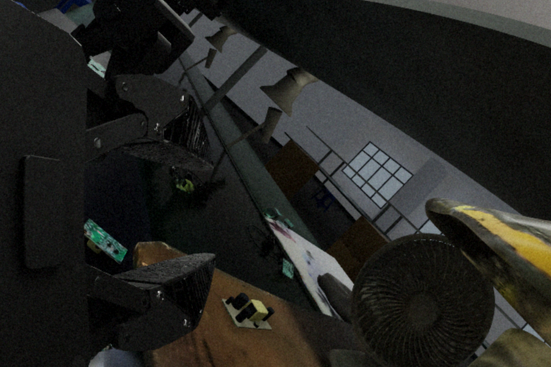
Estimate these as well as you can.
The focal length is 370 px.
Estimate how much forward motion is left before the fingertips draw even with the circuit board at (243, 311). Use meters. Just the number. 0.129
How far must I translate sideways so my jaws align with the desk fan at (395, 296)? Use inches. right: 4.6
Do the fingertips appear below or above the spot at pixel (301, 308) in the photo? Above
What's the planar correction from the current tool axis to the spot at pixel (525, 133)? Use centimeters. right: 28.1; up: 8.7
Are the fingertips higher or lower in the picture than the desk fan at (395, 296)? Higher
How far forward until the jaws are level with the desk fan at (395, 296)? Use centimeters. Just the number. 22.6
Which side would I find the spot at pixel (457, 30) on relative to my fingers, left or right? right
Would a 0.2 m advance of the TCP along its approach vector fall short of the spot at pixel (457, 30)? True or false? False
